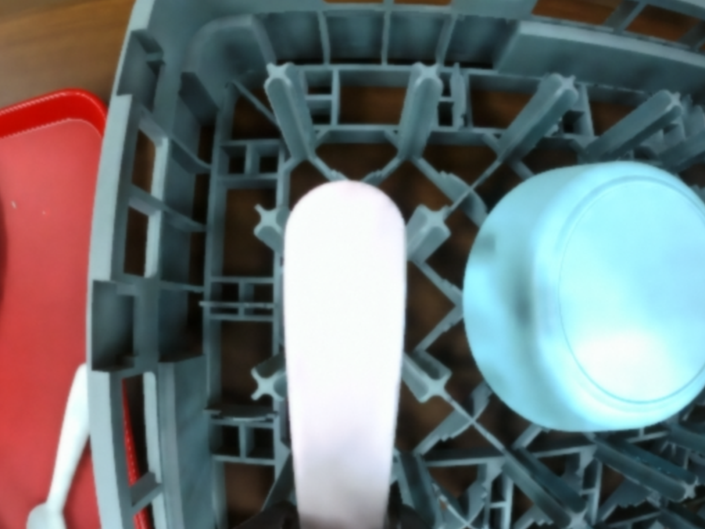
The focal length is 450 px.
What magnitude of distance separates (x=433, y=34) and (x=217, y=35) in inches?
4.42

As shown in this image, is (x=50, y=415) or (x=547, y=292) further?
(x=50, y=415)

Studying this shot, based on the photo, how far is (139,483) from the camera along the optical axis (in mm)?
157

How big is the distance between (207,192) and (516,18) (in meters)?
0.185

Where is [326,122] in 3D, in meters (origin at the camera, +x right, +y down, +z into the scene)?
(-0.015, -0.079, 0.243)

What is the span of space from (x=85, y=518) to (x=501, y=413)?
0.847ft

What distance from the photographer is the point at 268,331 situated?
23.2cm

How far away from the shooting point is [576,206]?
13.7 cm

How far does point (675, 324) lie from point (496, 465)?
0.378 feet

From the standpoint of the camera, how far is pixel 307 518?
0.234 ft

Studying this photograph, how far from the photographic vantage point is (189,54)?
0.601ft

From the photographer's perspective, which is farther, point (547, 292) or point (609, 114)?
point (609, 114)

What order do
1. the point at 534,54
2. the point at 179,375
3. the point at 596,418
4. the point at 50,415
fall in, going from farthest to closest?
the point at 50,415 > the point at 534,54 > the point at 179,375 > the point at 596,418

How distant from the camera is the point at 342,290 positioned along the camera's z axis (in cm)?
7.7

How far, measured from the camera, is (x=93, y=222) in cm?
13.5

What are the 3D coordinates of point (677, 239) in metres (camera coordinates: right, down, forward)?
(0.118, -0.008, 0.134)

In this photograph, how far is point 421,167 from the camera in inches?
8.80
